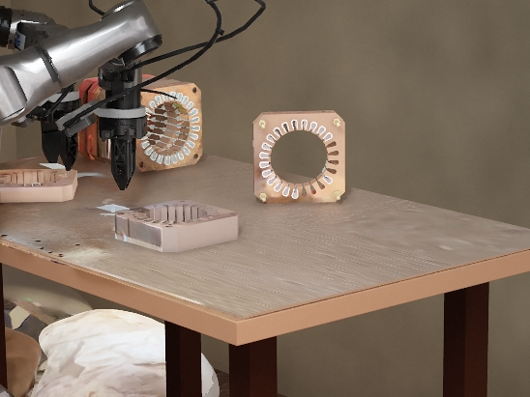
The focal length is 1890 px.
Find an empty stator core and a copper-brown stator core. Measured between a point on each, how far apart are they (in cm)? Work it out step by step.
Empty stator core: at (176, 236), depth ~ 242.2 cm
Copper-brown stator core: at (273, 186), depth ~ 268.2 cm
Difference across the image ~ 15.6 cm
Depth difference = 268.2 - 242.2 = 26.0 cm
Total distance = sqrt(difference across the image**2 + depth difference**2) = sqrt(15.6**2 + 26.0**2) = 30.3 cm
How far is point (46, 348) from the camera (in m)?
4.199
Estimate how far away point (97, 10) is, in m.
2.800
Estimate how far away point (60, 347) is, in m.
4.157
